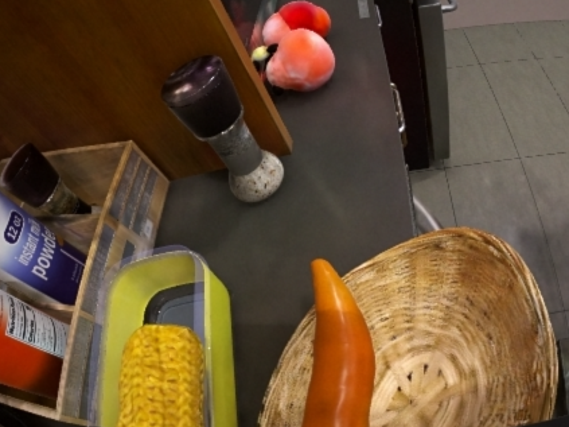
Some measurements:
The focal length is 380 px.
range to the salt grinder located at column 195, row 86: 28.5 centimetres
depth at the orange carrot located at column 350, row 376: 12.8 centimetres
the salt grinder located at column 195, row 86 ↔ the spot at column 494, row 154 distance: 132.3 centimetres
